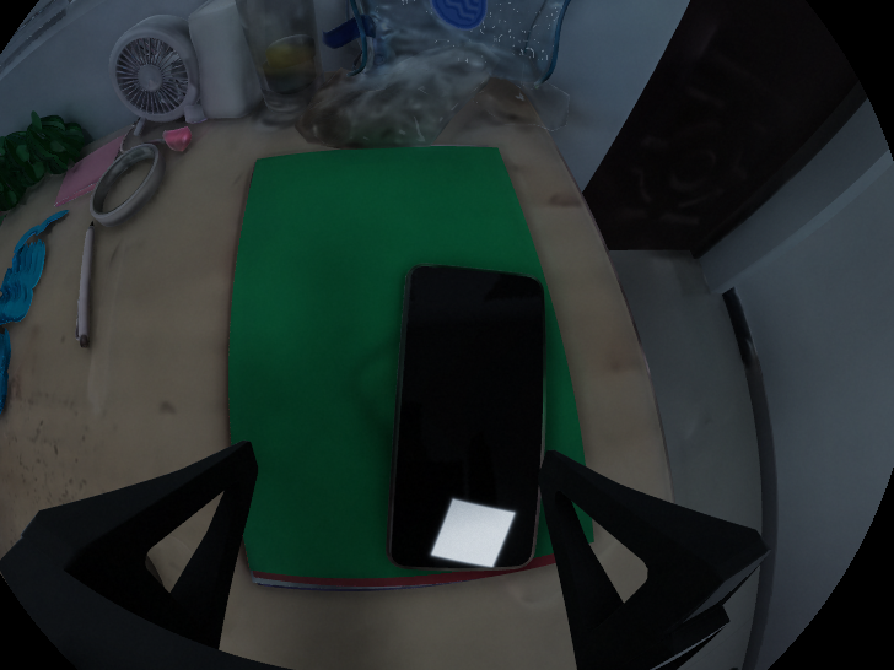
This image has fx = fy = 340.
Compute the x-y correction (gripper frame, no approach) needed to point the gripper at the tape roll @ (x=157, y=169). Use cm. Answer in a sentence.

To line the gripper up with the tape roll @ (x=157, y=169) in its own frame, it should move 22.9 cm to the left and 13.4 cm up.

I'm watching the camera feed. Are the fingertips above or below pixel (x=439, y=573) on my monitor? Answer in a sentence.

The fingertips appear above pixel (x=439, y=573) in the image.

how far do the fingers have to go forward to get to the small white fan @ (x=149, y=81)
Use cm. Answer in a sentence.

Along where the gripper points, the separation between its tips and the small white fan @ (x=149, y=81) is 20.6 cm.

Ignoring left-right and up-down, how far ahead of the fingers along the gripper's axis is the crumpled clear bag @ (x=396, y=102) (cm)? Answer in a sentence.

To be level with the crumpled clear bag @ (x=396, y=102), the gripper must still advance 18.7 cm.

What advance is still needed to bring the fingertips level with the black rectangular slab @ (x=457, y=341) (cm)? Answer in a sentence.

The approach-axis offset between the TCP and the black rectangular slab is 7.8 cm.

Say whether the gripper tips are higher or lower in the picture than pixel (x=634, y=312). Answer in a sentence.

The gripper tips are lower in the picture.

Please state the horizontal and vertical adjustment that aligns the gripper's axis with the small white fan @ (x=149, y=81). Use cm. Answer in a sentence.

To line the gripper up with the small white fan @ (x=149, y=81) in its own frame, it should move 26.5 cm to the left and 23.9 cm up.

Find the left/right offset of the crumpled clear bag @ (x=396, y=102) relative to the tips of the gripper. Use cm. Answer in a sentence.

For the fingers to line up with the crumpled clear bag @ (x=396, y=102), the hand should shift 0.5 cm to the left.

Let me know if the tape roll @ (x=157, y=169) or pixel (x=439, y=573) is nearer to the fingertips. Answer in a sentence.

Relative to the fingertips, the closer of the tape roll @ (x=157, y=169) and pixel (x=439, y=573) is pixel (x=439, y=573).

